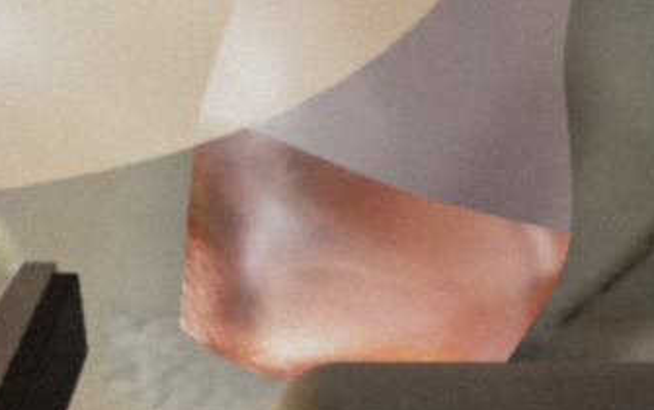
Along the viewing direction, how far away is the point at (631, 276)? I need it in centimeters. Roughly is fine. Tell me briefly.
It's roughly 22 cm from the lens.
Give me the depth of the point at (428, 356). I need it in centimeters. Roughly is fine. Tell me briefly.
About 19 cm from the camera.
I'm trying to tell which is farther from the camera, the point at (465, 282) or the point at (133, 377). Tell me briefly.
The point at (133, 377) is the farther one.
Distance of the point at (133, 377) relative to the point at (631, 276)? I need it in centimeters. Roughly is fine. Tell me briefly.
It comes to 11 cm.
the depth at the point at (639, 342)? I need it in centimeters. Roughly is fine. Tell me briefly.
Estimated at 22 cm.
